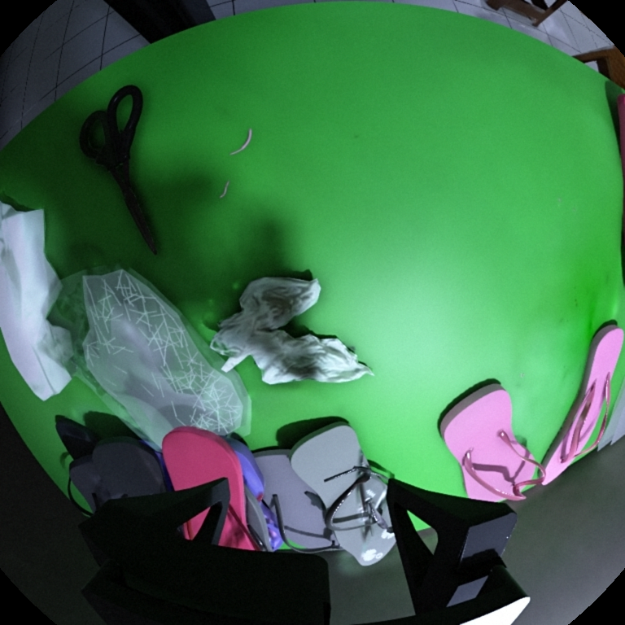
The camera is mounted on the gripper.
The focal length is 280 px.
Q1. Please give the horizontal and the vertical move that line up the jaws with the scissors.
[A] 0.136 m left, 0.211 m up
[B] 0.136 m right, 0.211 m down
[C] 0.136 m right, 0.211 m up
[D] 0.136 m left, 0.211 m down
A1. [A]

Q2. The crumpled white tissue @ <323, 360> sideways from the fingers: how far?
A2. 0.009 m right

Q3. the move, not forward, that aims the claw at the pink flip flop @ <596, 375>?
[A] 0.333 m right, 0.021 m down
[B] 0.333 m left, 0.021 m up
[C] 0.333 m right, 0.021 m up
[D] 0.333 m left, 0.021 m down
A3. [C]

Q4. How far must the fingertips go to be at point <228, 534>?
[A] 0.132 m
[B] 0.039 m
[C] 0.021 m
[D] 0.072 m
A4. [A]

Q5. Per the end effector's camera, does it need to go up or down to point at the crumpled white tissue @ <323, 360>?
[A] up
[B] down
A5. [A]

Q6. Determine the axial distance between the fingertips and the scissors.
A6. 0.007 m

